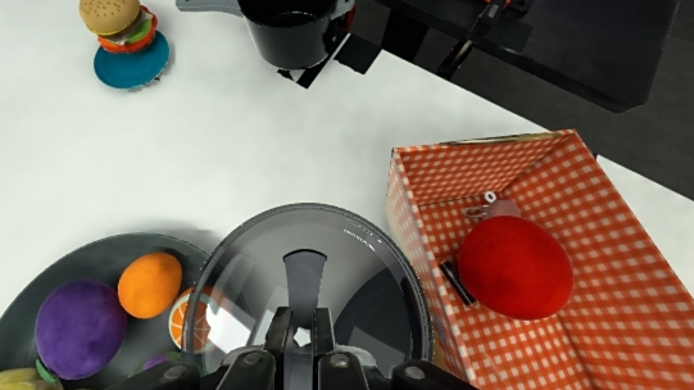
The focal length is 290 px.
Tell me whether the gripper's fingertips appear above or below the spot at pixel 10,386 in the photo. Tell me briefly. In the photo, the gripper's fingertips are above the spot at pixel 10,386.
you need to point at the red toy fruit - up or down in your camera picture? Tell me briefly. It's up.
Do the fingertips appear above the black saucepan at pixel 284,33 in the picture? No.
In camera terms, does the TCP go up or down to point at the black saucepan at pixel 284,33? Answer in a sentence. It has to go up to point at the black saucepan at pixel 284,33.
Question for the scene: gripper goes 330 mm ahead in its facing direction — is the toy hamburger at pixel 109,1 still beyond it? No
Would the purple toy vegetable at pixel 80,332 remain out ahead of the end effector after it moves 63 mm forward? Yes
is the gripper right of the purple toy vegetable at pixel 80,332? Yes
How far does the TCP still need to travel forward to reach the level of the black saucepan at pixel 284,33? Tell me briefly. About 160 mm.
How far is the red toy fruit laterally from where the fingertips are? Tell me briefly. About 141 mm to the right, I think.
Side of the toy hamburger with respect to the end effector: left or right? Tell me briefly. It's left for the toy hamburger.
